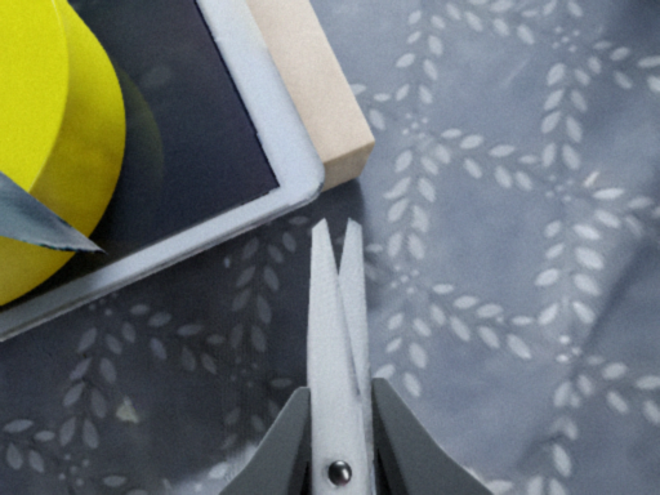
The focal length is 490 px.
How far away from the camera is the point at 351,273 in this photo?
0.393ft

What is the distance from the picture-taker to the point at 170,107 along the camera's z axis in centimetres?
19.1

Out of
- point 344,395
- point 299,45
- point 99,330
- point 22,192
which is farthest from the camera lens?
point 99,330

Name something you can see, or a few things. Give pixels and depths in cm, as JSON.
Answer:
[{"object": "black handled knife", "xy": [18, 209], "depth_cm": 13.9}]

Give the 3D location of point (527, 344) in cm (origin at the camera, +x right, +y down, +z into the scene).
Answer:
(8.7, 4.3, 21.7)

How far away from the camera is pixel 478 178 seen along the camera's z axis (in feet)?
0.764

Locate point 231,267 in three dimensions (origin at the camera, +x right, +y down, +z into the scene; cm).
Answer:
(-4.6, 0.9, 23.3)

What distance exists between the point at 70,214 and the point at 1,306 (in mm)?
48

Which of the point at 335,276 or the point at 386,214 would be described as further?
the point at 386,214

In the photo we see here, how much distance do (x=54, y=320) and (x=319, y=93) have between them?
6.24 inches

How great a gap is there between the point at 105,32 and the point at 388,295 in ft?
0.527

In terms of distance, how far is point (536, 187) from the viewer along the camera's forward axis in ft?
0.754

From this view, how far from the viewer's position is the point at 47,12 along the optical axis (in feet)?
0.491

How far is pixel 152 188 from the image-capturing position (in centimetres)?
18.6

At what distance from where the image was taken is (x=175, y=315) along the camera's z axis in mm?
229

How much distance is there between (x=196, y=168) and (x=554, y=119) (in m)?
0.167

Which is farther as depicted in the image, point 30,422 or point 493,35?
point 493,35

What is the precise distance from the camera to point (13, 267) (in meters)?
0.158
